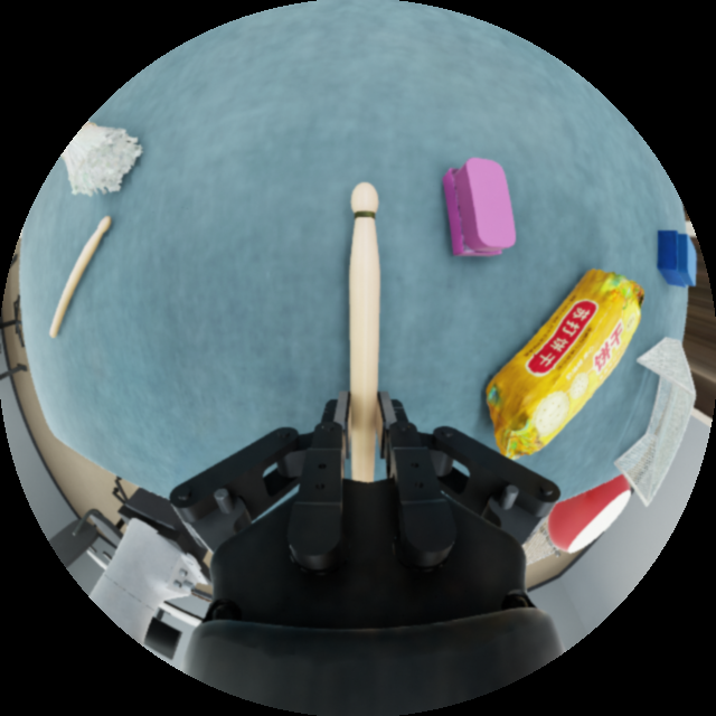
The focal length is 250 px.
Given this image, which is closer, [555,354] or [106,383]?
[555,354]

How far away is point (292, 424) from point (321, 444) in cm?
11.7

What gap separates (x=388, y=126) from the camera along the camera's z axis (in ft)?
0.42

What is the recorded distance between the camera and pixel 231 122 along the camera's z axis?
121mm

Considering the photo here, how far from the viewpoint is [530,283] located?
163 millimetres

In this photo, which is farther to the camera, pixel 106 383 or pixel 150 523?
pixel 150 523

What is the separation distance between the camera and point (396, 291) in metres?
0.17

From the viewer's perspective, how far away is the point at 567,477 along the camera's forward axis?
0.758ft

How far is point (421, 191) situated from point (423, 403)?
0.16 meters

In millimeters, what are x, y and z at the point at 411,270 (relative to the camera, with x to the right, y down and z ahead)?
(37, -61, 163)

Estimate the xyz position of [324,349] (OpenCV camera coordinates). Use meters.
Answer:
(-0.024, -0.006, 0.179)

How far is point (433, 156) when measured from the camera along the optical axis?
136 millimetres

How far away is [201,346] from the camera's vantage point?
178 millimetres

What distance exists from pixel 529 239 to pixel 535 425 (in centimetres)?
14.5

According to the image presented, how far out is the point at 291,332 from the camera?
17.6cm

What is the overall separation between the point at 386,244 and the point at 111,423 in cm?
39.5

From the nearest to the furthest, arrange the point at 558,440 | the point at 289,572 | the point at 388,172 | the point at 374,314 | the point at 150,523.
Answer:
1. the point at 289,572
2. the point at 374,314
3. the point at 388,172
4. the point at 558,440
5. the point at 150,523
